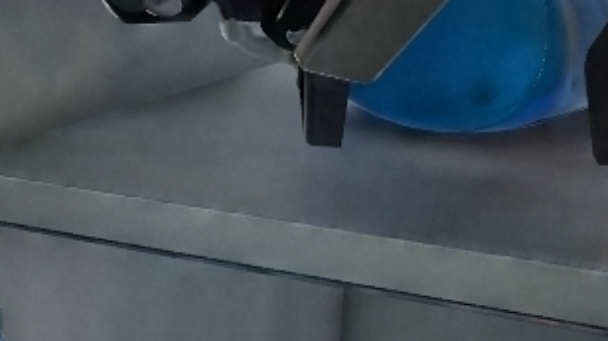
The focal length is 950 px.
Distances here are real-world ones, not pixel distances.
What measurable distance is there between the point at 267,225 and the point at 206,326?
15.8 cm

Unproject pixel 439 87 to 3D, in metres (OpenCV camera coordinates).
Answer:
(0.031, -0.019, 0.218)

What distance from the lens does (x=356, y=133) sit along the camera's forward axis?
0.727 ft

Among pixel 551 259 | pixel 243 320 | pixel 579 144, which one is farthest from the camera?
pixel 243 320

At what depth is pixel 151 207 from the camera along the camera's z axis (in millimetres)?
160

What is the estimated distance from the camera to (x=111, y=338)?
0.808ft

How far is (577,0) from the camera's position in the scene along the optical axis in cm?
22.9

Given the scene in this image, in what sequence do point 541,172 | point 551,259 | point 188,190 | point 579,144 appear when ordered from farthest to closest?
point 579,144, point 541,172, point 188,190, point 551,259

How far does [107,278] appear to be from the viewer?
0.240 m

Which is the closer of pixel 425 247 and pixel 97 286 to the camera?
pixel 425 247

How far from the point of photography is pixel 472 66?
21.2 cm

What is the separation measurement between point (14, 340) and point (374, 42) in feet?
0.426

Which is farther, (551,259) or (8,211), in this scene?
(8,211)

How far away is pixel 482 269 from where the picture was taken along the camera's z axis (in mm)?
142

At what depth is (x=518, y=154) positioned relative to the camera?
0.682ft

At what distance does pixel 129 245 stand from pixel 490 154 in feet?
0.278

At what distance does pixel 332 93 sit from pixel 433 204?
0.033 meters

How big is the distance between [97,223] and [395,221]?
5.2 centimetres

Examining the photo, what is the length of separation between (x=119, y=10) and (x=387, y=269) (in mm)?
58

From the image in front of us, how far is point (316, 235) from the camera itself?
0.151 meters

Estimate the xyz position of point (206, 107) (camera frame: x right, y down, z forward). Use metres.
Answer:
(-0.025, -0.016, 0.243)

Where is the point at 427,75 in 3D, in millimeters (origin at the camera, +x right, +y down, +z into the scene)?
(29, -22, 219)

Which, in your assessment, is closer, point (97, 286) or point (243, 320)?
point (97, 286)
